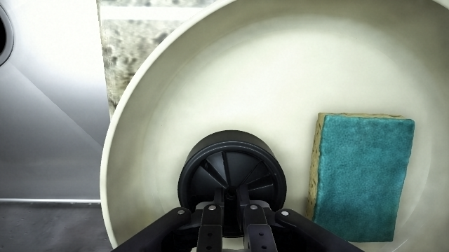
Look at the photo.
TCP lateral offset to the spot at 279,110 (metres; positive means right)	+0.040
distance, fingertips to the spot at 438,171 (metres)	0.182
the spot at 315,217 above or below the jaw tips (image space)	below
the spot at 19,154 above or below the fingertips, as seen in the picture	above
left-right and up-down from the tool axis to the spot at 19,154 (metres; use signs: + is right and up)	-0.335, -0.032
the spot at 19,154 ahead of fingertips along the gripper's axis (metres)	0.179
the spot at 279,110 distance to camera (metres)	0.193
